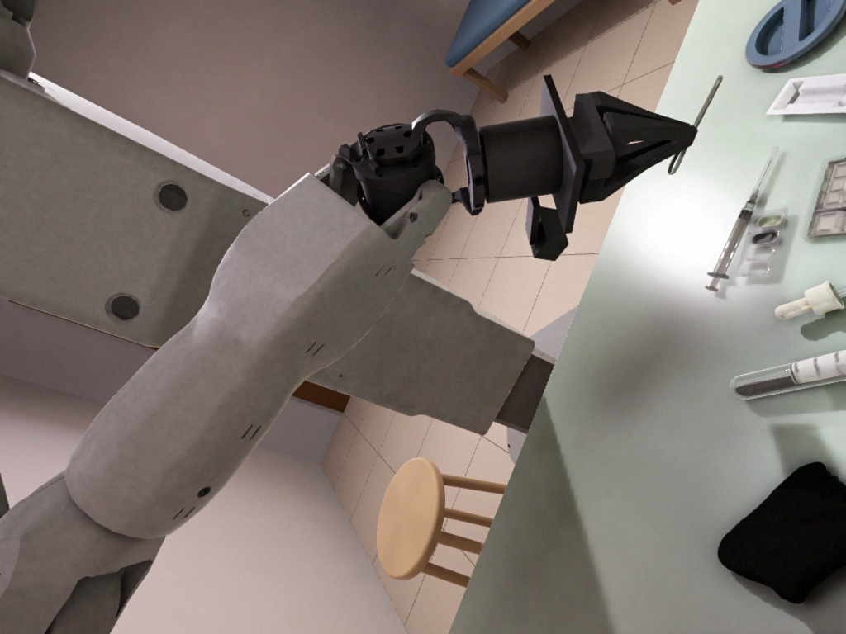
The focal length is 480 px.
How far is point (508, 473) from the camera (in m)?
1.715
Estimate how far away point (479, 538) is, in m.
1.711
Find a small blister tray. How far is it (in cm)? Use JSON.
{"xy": [773, 224], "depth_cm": 43.1}
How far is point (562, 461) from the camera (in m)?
0.541
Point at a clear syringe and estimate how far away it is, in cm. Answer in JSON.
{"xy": [742, 224], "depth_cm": 45.3}
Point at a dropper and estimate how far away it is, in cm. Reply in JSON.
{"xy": [822, 297], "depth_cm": 35.8}
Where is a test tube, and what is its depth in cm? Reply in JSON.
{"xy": [762, 384], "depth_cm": 37.3}
